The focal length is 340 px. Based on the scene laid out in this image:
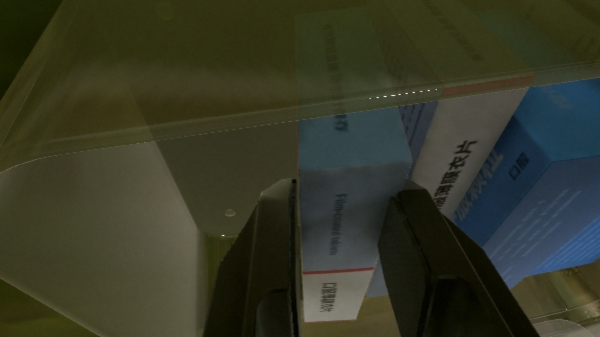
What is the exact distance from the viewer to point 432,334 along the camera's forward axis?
0.063 meters

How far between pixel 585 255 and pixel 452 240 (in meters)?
0.161

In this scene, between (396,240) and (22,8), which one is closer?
(396,240)

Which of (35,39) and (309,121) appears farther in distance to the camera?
(35,39)

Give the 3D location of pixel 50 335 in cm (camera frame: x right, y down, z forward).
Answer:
(-21.5, 14.4, 29.3)

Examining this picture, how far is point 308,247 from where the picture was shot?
3.80 inches

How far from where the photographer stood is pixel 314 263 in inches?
4.12

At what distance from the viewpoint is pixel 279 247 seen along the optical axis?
0.064 m

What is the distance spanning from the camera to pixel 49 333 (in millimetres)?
290

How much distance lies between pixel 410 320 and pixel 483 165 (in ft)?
0.201

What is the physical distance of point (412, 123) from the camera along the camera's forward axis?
3.83 inches

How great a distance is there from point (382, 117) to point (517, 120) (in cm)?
4.2

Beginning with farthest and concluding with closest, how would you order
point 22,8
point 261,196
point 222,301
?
point 22,8
point 261,196
point 222,301

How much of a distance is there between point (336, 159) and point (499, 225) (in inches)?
2.57

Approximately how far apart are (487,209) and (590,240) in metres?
0.089

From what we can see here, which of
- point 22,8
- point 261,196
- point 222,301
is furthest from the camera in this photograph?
point 22,8

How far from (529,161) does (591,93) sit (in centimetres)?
3.3

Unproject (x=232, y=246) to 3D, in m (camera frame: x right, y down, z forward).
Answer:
(-0.015, 0.017, 0.074)

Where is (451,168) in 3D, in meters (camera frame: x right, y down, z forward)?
(0.046, 0.000, 0.102)

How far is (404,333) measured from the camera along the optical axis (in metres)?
0.073

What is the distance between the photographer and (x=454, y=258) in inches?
2.30

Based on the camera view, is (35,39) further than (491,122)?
Yes

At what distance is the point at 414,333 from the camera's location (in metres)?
0.066
